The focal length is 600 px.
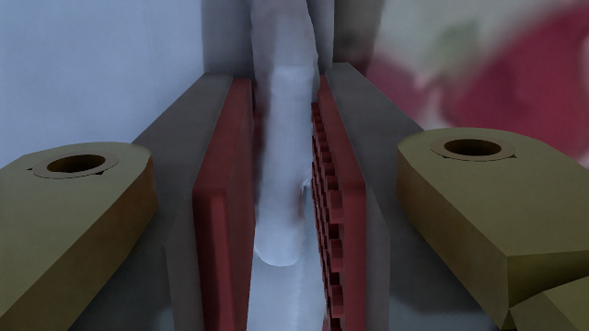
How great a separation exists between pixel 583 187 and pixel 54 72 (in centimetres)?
9.0

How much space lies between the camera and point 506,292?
0.093 ft

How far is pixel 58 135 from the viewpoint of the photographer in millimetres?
106

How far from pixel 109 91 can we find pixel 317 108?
0.040 meters

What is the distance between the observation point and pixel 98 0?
9.9 cm

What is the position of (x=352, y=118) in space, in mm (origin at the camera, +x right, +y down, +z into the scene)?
(7, -6, 70)

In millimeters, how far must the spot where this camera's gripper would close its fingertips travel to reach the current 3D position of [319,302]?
34

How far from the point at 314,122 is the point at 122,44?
40 millimetres

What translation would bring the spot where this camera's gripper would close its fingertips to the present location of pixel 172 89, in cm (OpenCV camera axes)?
(-1.9, -0.7, -0.3)

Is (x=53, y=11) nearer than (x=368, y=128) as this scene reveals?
No

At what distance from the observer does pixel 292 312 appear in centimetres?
11.5

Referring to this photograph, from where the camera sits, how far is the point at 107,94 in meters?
0.104

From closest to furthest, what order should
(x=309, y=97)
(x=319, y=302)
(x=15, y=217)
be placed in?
(x=15, y=217), (x=309, y=97), (x=319, y=302)

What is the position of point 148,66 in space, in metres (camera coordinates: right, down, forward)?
(-0.025, -0.017, 0.103)

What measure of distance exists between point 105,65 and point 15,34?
0.050 feet

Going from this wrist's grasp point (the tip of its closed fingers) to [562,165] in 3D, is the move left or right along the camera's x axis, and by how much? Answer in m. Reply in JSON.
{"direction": "right", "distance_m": 0.020}

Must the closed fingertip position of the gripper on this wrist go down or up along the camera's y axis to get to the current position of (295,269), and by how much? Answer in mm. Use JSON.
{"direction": "down", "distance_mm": 25}

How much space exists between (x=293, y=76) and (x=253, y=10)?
0.52 inches

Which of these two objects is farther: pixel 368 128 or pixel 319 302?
pixel 319 302

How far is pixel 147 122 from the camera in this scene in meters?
0.106

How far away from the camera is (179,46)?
101mm

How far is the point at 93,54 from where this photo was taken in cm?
10.1

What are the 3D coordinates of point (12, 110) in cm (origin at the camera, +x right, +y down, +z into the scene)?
(-4.9, -0.9, 10.4)

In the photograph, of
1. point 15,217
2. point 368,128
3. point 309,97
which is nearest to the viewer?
point 15,217

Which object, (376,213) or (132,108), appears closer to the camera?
(376,213)

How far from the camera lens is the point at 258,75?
9.0 centimetres
